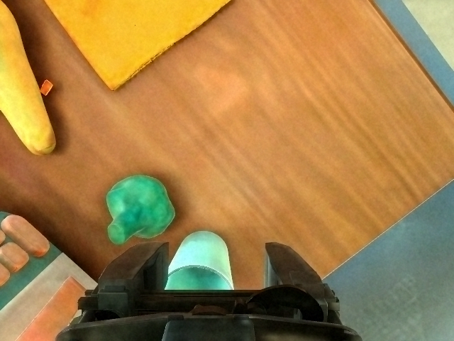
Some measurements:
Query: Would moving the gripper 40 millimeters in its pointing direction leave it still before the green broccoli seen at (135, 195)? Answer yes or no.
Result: yes
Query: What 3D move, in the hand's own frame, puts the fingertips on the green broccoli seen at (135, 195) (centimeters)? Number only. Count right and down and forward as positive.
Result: (-5.8, -1.9, 6.8)
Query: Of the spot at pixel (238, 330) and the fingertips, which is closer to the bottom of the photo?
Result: the spot at pixel (238, 330)
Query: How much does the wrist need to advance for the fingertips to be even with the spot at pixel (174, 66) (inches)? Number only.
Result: 3.7
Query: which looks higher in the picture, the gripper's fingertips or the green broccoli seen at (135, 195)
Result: the green broccoli seen at (135, 195)
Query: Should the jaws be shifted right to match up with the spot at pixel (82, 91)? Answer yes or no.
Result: no
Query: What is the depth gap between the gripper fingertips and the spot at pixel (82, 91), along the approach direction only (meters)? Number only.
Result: 0.096
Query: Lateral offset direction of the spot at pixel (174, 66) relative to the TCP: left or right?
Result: left
